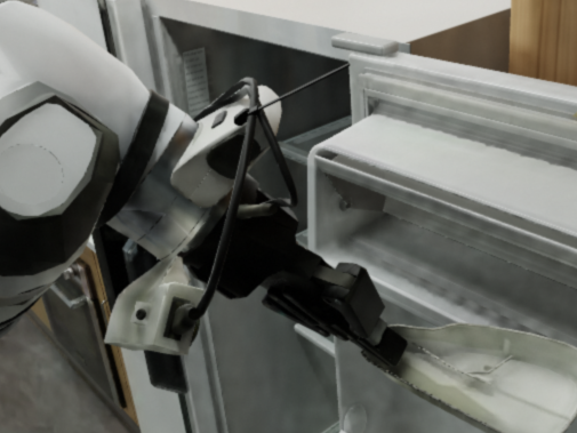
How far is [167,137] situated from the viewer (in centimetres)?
43.9

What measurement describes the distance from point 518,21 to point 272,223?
433 millimetres

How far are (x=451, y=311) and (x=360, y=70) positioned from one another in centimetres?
25.9

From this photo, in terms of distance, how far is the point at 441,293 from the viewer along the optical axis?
0.629 meters

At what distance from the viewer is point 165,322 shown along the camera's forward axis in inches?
15.38

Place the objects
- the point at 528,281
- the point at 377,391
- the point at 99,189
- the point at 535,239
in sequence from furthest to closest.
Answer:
the point at 377,391
the point at 528,281
the point at 535,239
the point at 99,189

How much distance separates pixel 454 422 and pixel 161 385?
71.0 cm

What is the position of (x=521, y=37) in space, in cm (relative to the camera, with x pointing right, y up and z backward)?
(24.7, 19.0, -76.1)

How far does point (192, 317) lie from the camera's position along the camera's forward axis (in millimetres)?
364

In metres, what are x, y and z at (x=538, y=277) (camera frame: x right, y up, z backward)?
(0.215, -0.052, -0.623)

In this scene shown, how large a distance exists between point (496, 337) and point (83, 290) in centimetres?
203.7

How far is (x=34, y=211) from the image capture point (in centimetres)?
36.1

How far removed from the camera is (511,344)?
517mm

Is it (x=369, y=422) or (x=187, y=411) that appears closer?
(x=369, y=422)

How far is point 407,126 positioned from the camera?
676 millimetres

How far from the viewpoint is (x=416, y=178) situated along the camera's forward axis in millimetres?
574

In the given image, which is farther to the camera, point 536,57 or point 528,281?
point 536,57
